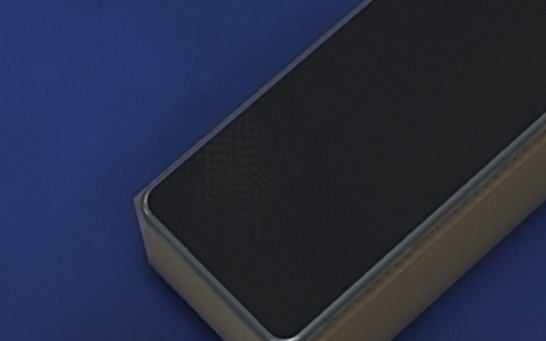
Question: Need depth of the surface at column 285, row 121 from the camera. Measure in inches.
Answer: 31.9 inches.

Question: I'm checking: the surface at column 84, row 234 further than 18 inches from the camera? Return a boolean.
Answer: True

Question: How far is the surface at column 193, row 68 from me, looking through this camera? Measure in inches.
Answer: 35.4 inches.

